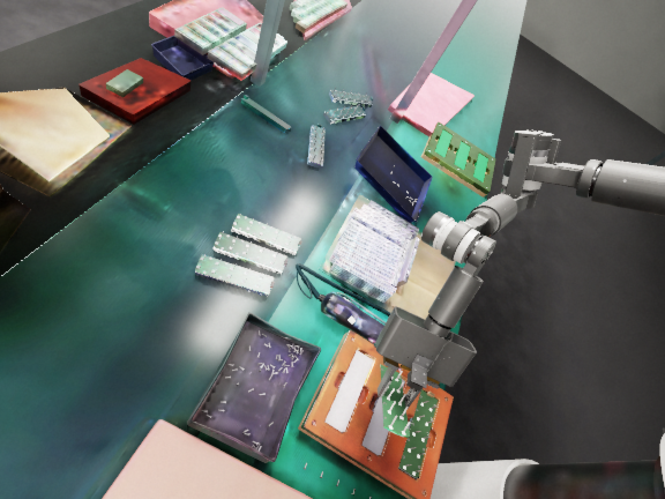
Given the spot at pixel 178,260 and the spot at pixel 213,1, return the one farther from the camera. the spot at pixel 213,1
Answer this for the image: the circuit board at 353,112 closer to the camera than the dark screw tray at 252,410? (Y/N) N
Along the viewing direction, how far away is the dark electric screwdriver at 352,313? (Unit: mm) It's 806 millimetres away.
